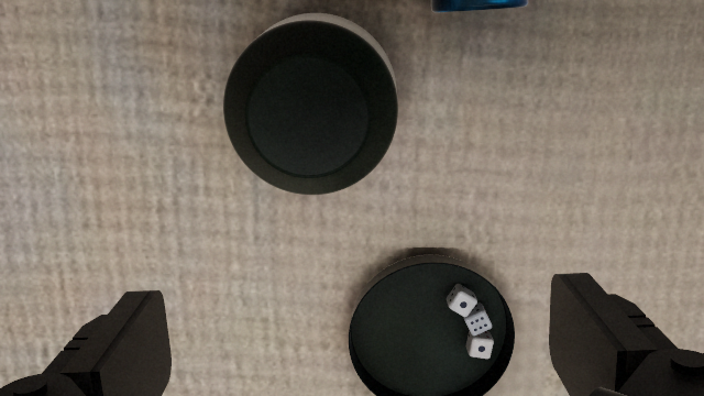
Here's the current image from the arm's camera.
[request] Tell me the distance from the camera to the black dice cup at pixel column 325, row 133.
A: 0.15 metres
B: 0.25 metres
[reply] B
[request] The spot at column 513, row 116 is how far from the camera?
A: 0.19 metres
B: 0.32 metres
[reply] B
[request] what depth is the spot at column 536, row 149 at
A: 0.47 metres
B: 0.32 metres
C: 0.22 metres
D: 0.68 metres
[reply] B
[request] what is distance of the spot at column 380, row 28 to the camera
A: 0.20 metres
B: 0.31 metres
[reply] B
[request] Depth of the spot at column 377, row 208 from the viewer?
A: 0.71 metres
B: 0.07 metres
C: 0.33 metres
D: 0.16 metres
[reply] C
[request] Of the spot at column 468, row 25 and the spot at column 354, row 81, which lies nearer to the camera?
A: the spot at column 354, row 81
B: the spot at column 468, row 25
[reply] A
